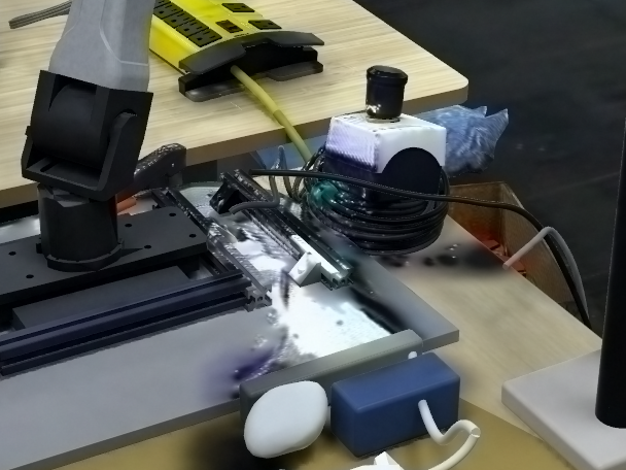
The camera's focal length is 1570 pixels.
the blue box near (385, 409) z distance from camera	3.7 ft
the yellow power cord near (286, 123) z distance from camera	5.1 ft
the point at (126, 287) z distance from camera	4.2 ft
